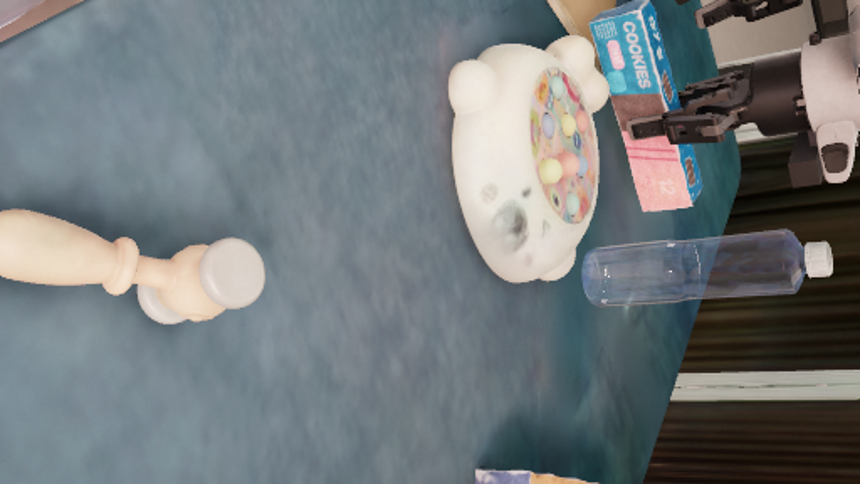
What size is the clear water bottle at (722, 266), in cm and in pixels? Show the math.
True span ≈ 21.1 cm
Edge pixels: (583, 279), (804, 259)
Span in the image = √((804 - 583)² + (279 - 259)²) = 222 px
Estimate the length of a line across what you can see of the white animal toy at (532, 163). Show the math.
True span ≈ 20.3 cm
Edge pixels: (526, 45), (538, 277)
Span in the image = √((538 - 526)² + (277 - 45)²) = 232 px
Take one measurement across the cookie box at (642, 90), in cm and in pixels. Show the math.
True span ≈ 21.5 cm
Edge pixels: (619, 6), (676, 208)
Span in the image = √((676 - 619)² + (208 - 6)²) = 210 px
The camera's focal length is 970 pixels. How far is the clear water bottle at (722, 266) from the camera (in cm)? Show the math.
Depth = focal length × true span / span in the image = 970 × 21.1 / 222 = 92.2 cm
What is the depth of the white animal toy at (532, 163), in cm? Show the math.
Depth = focal length × true span / span in the image = 970 × 20.3 / 232 = 84.9 cm
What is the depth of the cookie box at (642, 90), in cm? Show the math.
Depth = focal length × true span / span in the image = 970 × 21.5 / 210 = 99.3 cm
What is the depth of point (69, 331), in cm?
46.8
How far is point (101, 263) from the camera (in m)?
0.444
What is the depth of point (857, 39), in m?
0.784
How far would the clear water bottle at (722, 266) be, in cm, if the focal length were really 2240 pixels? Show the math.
Depth = focal length × true span / span in the image = 2240 × 21.1 / 222 = 212.9 cm
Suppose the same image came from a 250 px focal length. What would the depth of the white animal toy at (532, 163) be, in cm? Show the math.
Depth = focal length × true span / span in the image = 250 × 20.3 / 232 = 21.9 cm
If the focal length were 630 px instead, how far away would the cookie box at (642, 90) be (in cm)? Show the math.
Depth = focal length × true span / span in the image = 630 × 21.5 / 210 = 64.5 cm
